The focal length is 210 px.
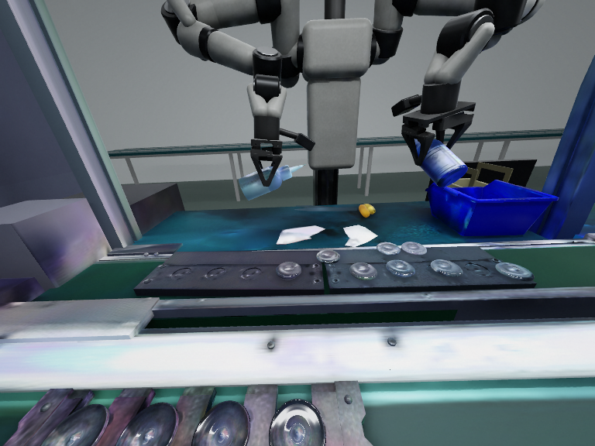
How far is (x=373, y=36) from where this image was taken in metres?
0.588

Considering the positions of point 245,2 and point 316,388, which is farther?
point 245,2

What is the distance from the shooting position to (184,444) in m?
0.146

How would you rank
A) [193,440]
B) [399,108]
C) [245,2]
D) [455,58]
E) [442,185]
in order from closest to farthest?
1. [193,440]
2. [455,58]
3. [442,185]
4. [399,108]
5. [245,2]

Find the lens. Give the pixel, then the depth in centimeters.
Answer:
[358,271], 29.2 centimeters

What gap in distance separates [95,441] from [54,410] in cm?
5.5

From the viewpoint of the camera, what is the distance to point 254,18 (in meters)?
0.543

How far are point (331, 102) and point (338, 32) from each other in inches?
6.57

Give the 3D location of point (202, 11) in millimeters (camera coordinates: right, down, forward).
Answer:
(-234, -521, 507)

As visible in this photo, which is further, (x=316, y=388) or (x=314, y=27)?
(x=314, y=27)

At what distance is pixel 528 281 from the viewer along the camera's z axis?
0.271 meters

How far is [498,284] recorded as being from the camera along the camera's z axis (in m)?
0.269

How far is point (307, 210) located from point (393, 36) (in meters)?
0.556

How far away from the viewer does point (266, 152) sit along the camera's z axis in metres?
0.432

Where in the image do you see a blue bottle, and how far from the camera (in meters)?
(249,187), 0.478 meters

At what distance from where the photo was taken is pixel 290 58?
0.618m

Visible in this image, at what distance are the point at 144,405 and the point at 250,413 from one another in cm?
9.2

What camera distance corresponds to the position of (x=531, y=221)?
1.281 ft

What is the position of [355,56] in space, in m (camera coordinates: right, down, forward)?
(0.167, -0.473, 0.587)

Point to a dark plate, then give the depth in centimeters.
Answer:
[225,272], 31.6 centimeters

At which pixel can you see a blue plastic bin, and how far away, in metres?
[483, 204], 0.371 metres
